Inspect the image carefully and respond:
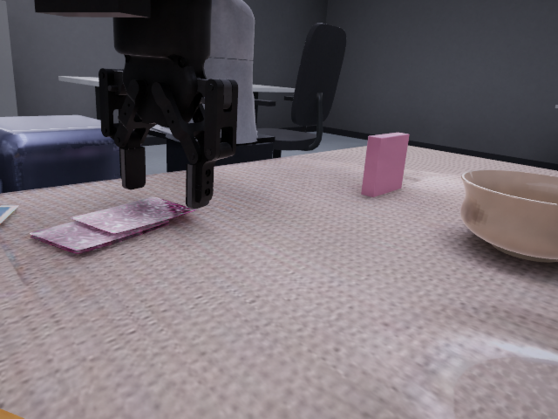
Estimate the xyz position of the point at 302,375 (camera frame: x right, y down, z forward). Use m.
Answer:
(0.010, 0.074, 0.202)

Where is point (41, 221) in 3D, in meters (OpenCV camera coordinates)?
(-0.193, 0.010, 0.367)

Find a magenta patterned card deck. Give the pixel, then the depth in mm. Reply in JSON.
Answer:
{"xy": [107, 223], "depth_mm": 353}

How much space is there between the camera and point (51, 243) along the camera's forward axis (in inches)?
12.62

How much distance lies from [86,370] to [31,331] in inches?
1.82

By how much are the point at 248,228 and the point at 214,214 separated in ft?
0.15

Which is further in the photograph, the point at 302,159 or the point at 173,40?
the point at 302,159

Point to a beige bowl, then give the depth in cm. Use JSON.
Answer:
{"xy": [529, 235], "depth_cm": 32.1}

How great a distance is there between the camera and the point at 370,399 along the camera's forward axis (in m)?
0.19

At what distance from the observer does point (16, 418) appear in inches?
2.68

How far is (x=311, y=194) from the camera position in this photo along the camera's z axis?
1.652 ft

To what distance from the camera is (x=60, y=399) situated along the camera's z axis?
17.8 cm

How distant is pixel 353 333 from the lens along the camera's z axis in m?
0.24

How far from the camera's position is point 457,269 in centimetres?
32.8

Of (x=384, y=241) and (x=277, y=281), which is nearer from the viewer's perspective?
(x=277, y=281)

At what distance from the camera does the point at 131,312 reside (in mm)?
243

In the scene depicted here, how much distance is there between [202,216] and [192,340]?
0.20m

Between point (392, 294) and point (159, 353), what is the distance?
0.481ft

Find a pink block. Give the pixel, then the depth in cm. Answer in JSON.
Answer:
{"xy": [386, 177], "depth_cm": 51.6}
